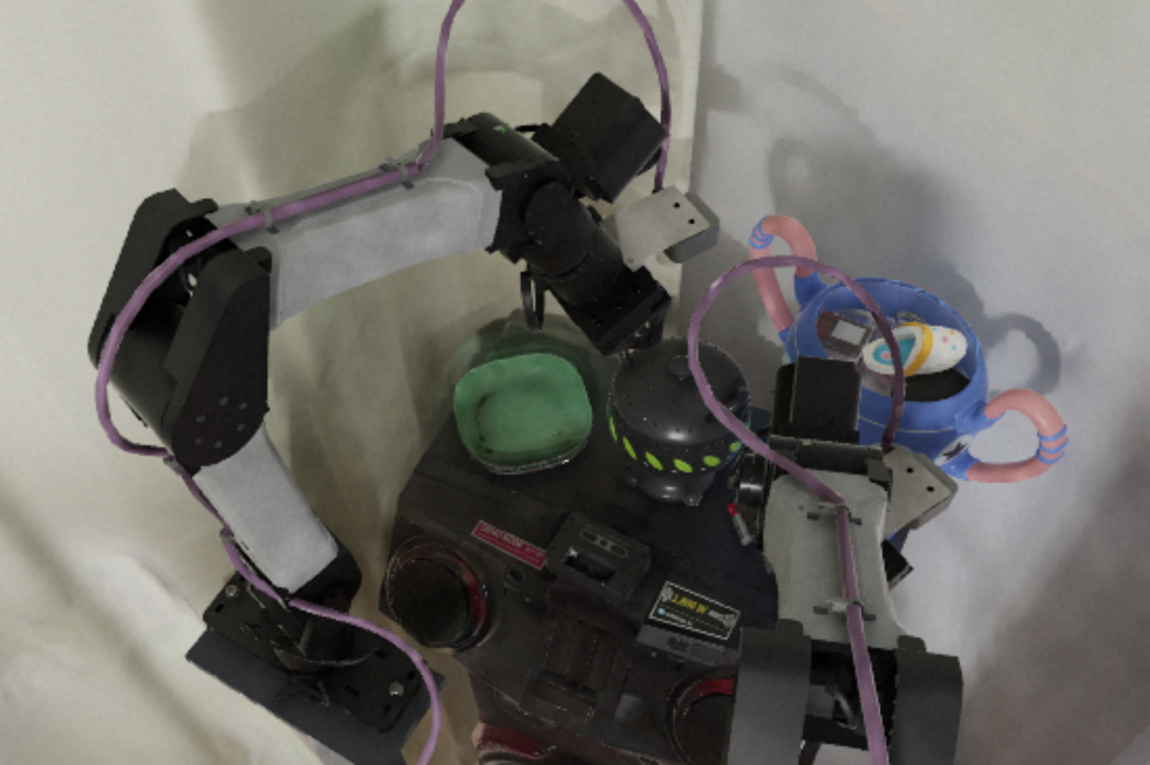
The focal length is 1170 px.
To fit around the green bowl at (494, 429), the fingers should spread 5 inches.
From the lens, the green bowl at (494, 429) is about 47 inches away.
The range from the camera to the black pot at (691, 469) is 41 inches.
